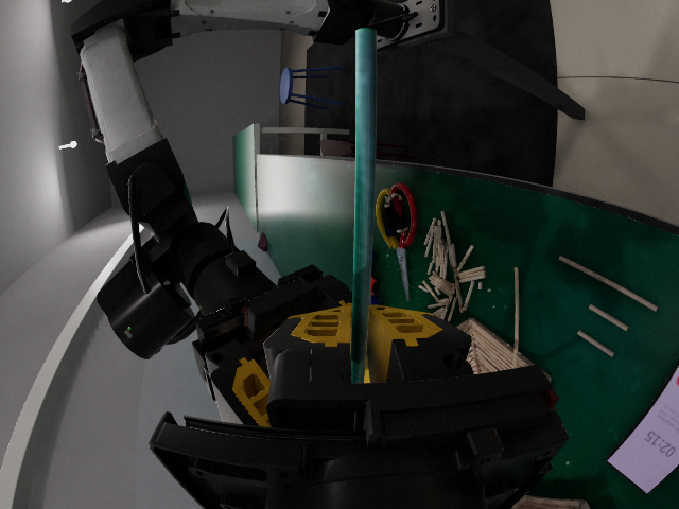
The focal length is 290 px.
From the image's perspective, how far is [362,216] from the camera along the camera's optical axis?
107mm

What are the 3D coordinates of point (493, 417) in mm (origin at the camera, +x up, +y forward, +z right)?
(-35, 51, 34)

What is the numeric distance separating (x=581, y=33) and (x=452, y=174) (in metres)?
0.93

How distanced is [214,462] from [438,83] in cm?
158.0

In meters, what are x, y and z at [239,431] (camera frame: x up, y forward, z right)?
(-0.040, 0.055, -0.022)

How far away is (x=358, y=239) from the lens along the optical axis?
0.11m

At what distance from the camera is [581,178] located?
2.365ft

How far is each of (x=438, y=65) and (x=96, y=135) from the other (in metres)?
1.50

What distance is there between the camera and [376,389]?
0.199ft

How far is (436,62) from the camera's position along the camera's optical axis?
1.21m

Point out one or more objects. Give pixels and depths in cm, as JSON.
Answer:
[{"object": "glue stick", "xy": [363, 86], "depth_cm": 8.9}, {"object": "long light wooden stick", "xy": [596, 277], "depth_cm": 19.8}]

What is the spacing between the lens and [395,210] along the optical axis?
0.47 m

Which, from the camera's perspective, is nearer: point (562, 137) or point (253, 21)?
point (253, 21)

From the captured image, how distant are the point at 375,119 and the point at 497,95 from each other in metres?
1.23

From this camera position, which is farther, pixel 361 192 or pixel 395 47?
pixel 395 47

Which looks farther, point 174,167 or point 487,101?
point 487,101

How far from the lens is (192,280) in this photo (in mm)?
207

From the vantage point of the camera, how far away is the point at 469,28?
96.6 cm
